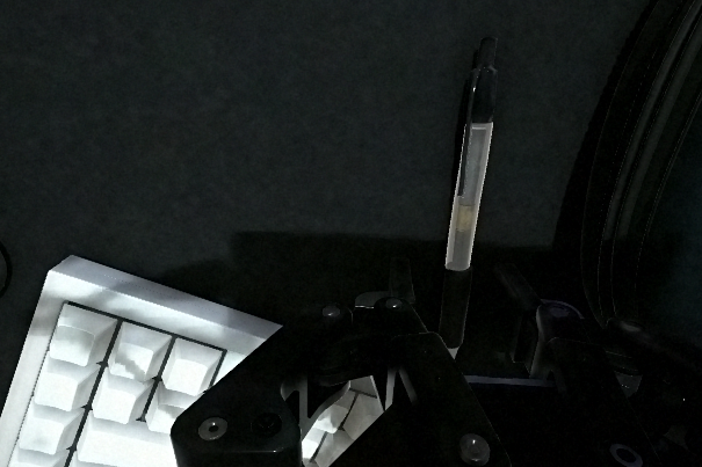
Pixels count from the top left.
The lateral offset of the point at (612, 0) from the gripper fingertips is 5 centimetres to the right.
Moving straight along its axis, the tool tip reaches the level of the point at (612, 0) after 2 centimetres.
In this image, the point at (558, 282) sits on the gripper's right.
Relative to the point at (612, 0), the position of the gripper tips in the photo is lower.
